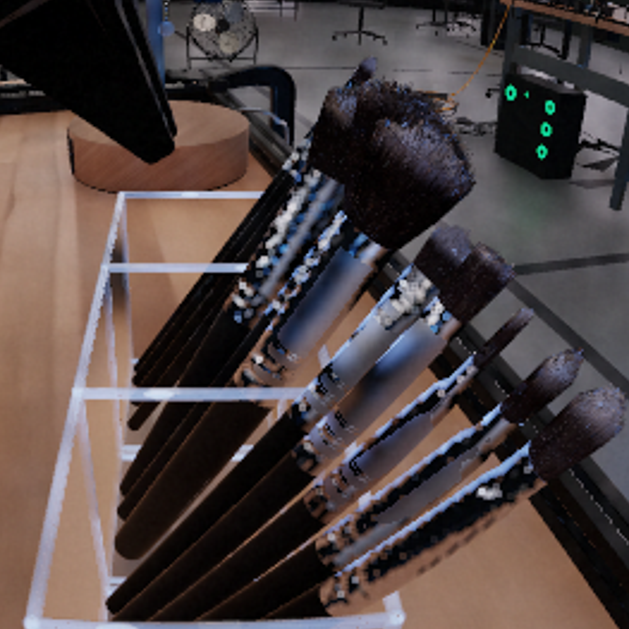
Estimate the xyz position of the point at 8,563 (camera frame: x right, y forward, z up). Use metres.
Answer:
(-0.091, 0.176, -0.079)

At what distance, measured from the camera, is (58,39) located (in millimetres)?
176

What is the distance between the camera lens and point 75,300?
12.23 inches

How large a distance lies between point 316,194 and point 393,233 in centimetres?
4.4

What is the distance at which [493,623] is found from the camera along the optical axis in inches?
7.14

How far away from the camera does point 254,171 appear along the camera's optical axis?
1.620 feet

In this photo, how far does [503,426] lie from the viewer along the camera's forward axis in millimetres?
89

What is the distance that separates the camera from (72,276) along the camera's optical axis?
331mm

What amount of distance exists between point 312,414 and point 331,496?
0.025 meters

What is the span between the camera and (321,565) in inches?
4.15

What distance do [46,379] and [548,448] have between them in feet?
0.741

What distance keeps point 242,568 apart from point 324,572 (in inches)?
0.95

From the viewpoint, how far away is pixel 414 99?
0.144 metres

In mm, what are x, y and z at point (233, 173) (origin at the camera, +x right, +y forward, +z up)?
(-58, 463, 102)
